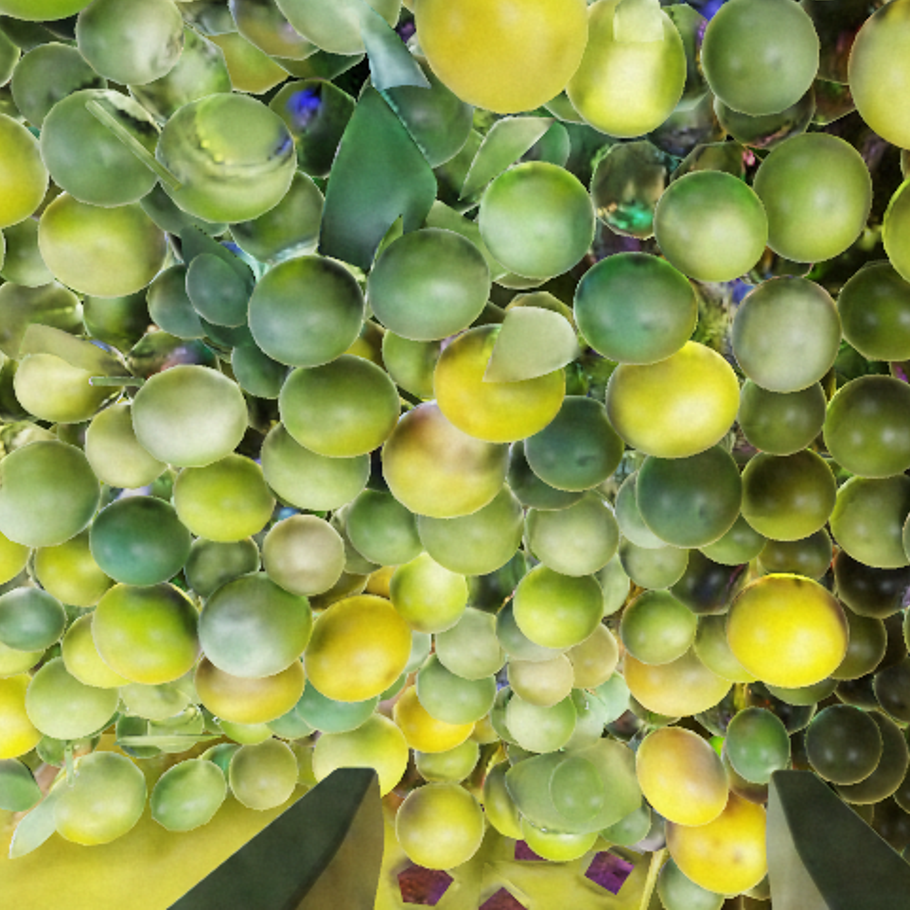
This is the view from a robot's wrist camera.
How far does the arm still need to advance before the fingertips are even with the yellow calamansi @ (x=339, y=651)? -> ~4.9 inches
Do we move right or left to line up with the yellow calamansi @ (x=339, y=651)? -> left
From the fingertips, how would one move along the gripper's axes to arrive at the green fruit @ (x=422, y=286)? -> left by 1.1 inches; up by 0.8 inches; forward by 3.6 inches
